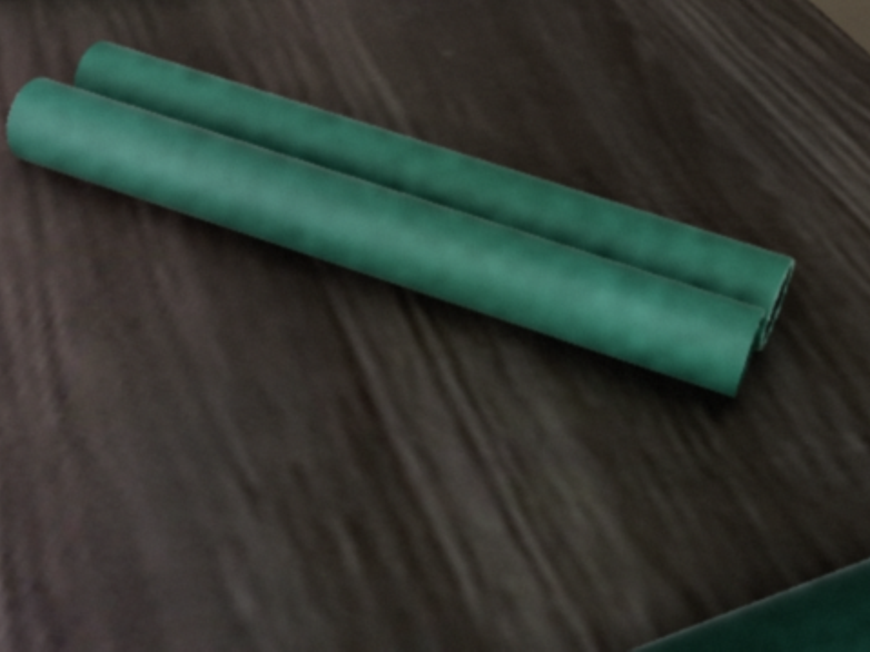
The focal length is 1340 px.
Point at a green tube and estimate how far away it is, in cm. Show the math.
Pixel: (429, 242)
Opposite edges: (11, 107), (751, 354)
Size in the image = sqrt((751 - 11)**2 + (354 - 107)**2) = 780 px
Physical size ~ 17.9 cm
Distance = focal length * physical size / size in the image = 1340 * 17.9 / 780 = 30.8 cm
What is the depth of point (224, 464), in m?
0.259
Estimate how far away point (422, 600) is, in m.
0.235
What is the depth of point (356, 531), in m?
0.247
